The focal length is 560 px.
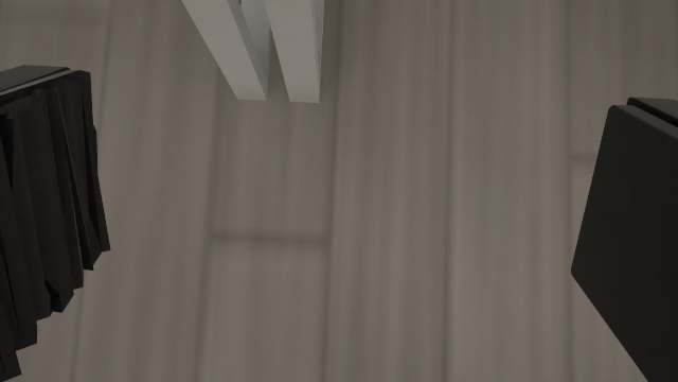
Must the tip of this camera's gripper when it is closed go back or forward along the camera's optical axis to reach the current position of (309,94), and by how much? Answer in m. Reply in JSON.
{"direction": "forward", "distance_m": 0.653}

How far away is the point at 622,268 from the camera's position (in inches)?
2.82

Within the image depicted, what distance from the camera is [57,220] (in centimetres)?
7.0

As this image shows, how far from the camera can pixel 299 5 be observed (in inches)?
19.03

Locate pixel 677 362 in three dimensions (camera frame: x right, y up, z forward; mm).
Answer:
(36, -18, 59)

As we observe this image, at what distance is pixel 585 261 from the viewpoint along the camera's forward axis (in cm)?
8.2

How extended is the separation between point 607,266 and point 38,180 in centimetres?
7.3

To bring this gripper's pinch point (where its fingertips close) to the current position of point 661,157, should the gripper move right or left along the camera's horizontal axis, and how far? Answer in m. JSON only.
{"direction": "right", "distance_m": 0.036}

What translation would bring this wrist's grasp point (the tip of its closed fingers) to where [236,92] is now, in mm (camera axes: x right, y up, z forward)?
(-136, 128, 659)

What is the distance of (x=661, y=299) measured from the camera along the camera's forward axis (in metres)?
0.063

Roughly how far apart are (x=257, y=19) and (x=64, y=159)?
73.0 centimetres

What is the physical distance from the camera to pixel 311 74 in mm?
657

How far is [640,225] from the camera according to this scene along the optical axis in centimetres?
6.8

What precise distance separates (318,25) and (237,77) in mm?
150

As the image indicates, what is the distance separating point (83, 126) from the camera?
7.5cm

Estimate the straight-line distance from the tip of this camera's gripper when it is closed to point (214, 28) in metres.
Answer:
0.496

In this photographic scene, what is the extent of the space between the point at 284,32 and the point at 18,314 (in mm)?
506

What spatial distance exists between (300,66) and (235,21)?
0.122 metres

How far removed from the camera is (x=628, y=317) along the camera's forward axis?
0.069 metres

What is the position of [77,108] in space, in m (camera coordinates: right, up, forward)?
(-0.034, 0.011, 0.074)

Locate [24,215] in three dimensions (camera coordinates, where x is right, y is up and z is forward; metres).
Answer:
(-0.036, -0.003, 0.063)
